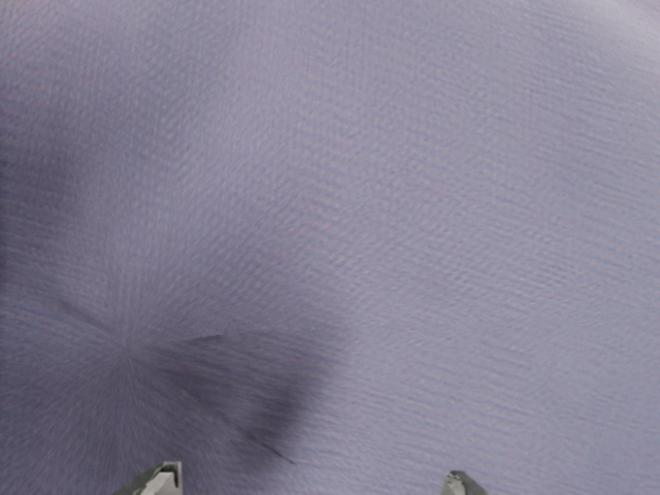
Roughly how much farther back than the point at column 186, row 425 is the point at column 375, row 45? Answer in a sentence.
In this image, the point at column 375, row 45 is behind the point at column 186, row 425 by roughly 25 mm.
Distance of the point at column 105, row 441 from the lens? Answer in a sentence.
From where the picture was taken, the point at column 105, row 441 is about 135 mm away.
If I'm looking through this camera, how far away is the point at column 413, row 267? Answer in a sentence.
From where the picture was taken, the point at column 413, row 267 is about 146 mm away.
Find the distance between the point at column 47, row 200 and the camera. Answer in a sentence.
In this image, the depth of the point at column 47, row 200 is roughly 152 mm.
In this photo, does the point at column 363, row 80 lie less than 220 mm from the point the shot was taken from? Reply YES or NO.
YES.
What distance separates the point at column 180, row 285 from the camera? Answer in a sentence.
Relative to the camera, the point at column 180, row 285 sits at a depth of 146 mm.
